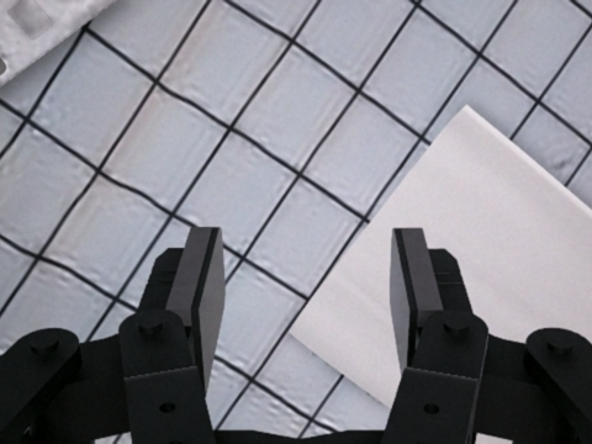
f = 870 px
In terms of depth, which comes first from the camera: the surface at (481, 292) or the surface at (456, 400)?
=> The surface at (456, 400).
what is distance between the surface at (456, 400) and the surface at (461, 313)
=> About 0.032 meters.
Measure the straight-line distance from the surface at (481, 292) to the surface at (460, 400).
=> About 0.302 meters.
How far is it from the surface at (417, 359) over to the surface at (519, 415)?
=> About 0.023 meters.
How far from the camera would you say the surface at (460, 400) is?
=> About 0.136 meters.
